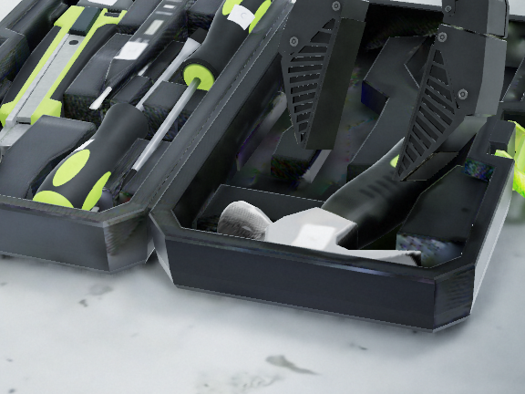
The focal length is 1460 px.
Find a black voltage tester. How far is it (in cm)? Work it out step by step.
Position in the image: (128, 57)
Endpoints: (127, 41), (152, 62)
Span in the image = sqrt((152 - 127)**2 + (62 - 41)**2) = 33 px
Actual span ~ 1.8 cm
Depth = focal length * actual span / span in the image = 1460 * 1.8 / 33 = 79.6 cm
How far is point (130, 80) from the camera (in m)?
0.792
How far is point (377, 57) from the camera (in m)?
0.816
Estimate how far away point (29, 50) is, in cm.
82.2
